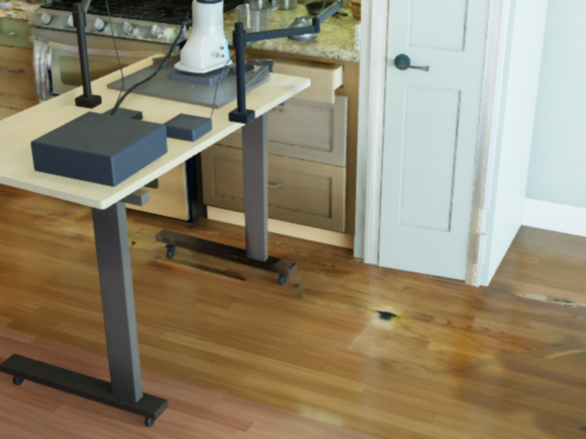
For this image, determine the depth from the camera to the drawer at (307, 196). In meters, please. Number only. 3.93
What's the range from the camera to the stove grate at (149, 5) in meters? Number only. 4.11
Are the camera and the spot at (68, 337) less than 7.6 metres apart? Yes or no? yes
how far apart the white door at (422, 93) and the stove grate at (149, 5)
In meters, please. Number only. 1.35
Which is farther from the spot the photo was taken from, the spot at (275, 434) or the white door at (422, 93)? white door at (422, 93)
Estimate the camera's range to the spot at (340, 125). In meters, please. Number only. 3.72
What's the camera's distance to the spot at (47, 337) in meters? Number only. 3.44
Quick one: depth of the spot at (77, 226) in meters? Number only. 4.26
